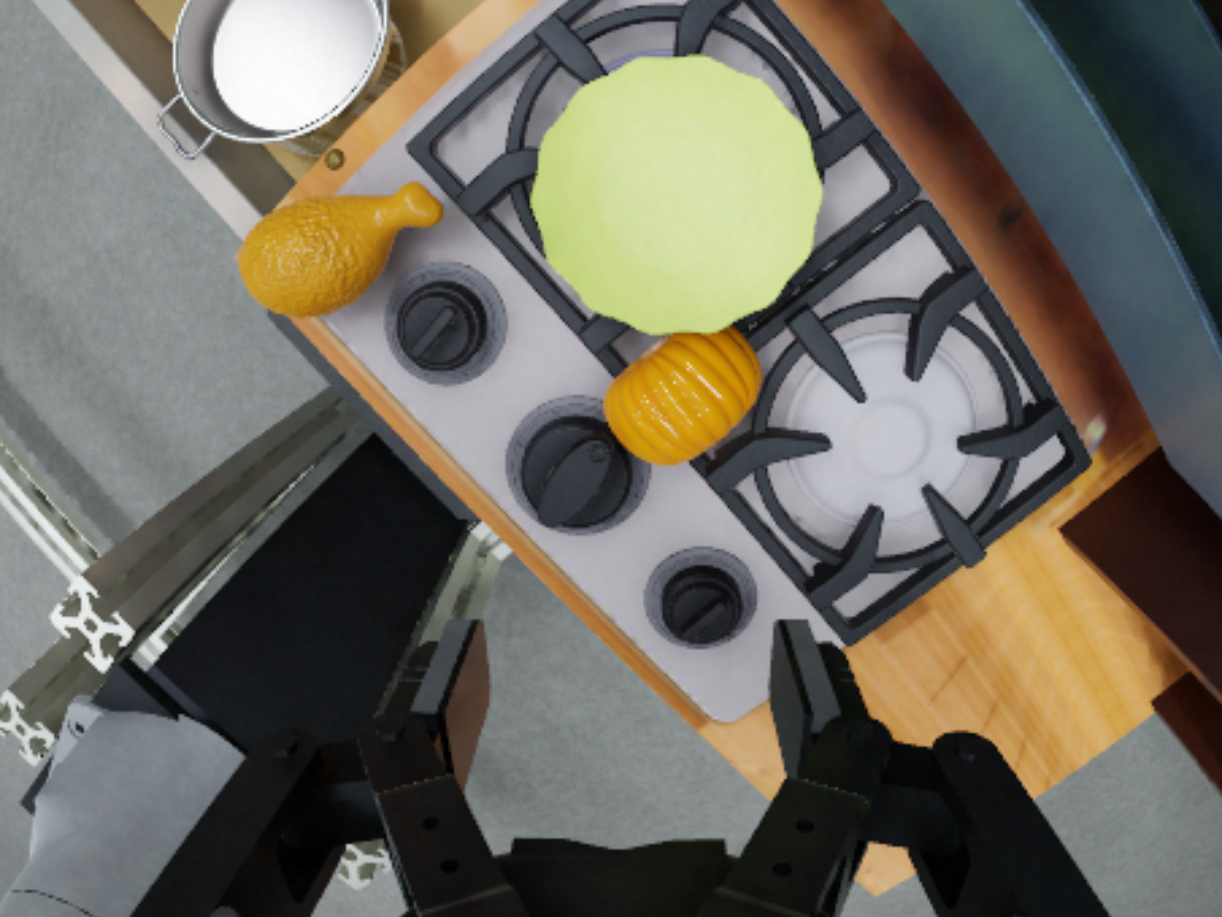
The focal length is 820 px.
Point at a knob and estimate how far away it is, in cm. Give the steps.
Location: (555, 490)
Opposite edges: (529, 414), (616, 524)
Apparent size = √((616 − 529)² + (524 − 414)²) = 140 px
Real size ≈ 6.2 cm
Depth = focal length × real size ÷ apparent size = 820 × 6.2 ÷ 140 = 36.3 cm
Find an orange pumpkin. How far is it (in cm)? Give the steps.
Location: (677, 412)
Opposite edges: (624, 445), (747, 340)
Apparent size = √((747 − 624)² + (445 − 340)²) = 162 px
Real size ≈ 6.3 cm
Depth = focal length × real size ÷ apparent size = 820 × 6.3 ÷ 162 = 31.9 cm
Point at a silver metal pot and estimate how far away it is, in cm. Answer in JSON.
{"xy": [282, 60], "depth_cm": 32.6}
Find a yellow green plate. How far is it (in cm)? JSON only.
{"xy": [696, 206], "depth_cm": 28.8}
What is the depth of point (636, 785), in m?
1.172
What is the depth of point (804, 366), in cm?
33.6
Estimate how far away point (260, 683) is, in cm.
47.7
